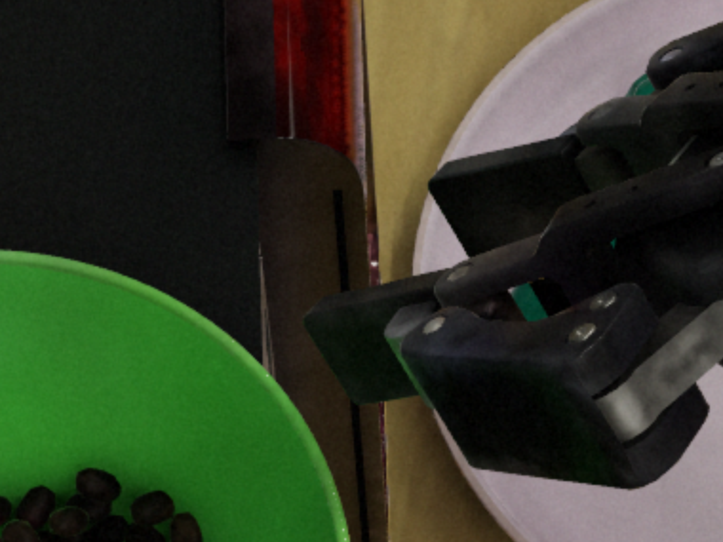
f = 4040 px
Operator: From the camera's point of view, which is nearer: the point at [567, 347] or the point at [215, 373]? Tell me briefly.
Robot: Closer: the point at [567, 347]
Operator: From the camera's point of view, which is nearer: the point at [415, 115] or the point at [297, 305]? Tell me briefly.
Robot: Closer: the point at [297, 305]
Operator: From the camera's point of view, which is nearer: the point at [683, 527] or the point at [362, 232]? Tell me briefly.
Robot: Closer: the point at [362, 232]
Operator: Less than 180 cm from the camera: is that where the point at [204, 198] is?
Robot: yep
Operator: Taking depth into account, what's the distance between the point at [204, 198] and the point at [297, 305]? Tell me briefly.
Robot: About 8.0 cm, straight-line.
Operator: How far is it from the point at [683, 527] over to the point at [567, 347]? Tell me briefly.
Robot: 52.3 cm
